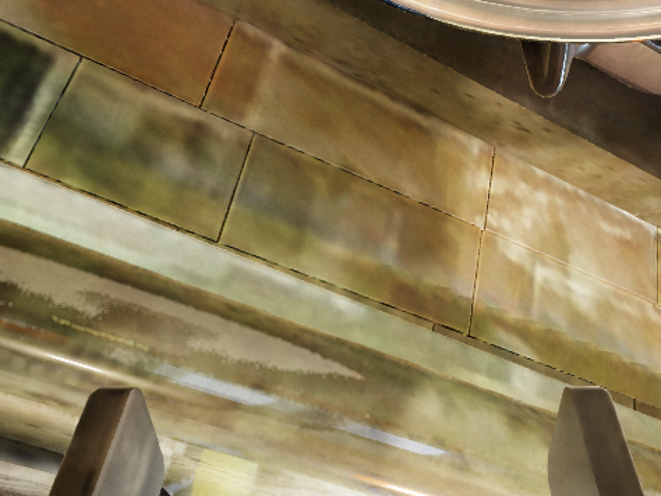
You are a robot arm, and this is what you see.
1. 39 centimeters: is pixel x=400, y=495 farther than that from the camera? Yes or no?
no
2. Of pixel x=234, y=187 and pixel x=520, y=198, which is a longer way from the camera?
pixel x=520, y=198
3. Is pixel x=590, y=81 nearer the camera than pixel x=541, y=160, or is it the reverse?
pixel x=590, y=81
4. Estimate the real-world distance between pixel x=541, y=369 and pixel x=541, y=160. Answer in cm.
9.6 centimeters
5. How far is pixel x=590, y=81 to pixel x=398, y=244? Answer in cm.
9.4 centimeters
